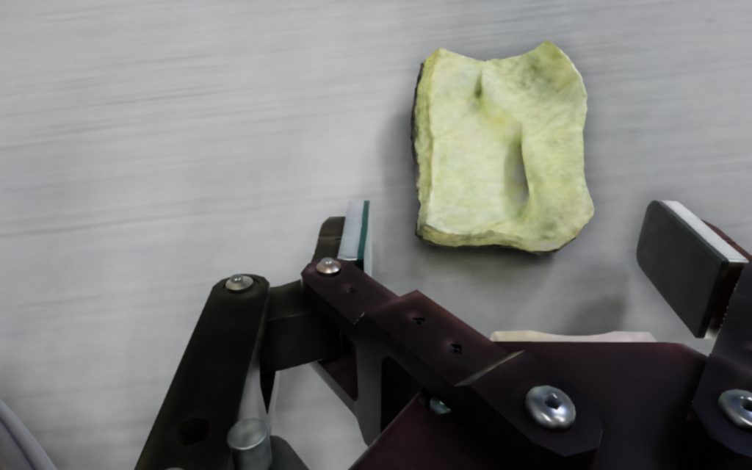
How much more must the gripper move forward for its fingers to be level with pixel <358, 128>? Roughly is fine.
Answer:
~3 centimetres
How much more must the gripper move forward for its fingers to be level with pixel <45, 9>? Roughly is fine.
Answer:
~6 centimetres
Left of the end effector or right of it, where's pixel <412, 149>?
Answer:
left
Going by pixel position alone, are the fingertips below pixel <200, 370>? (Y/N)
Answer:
N
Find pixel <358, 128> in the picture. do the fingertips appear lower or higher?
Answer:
lower
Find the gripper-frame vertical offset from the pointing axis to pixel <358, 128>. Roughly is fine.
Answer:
up 2 centimetres
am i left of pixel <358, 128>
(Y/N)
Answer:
N
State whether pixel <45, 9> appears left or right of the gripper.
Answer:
left
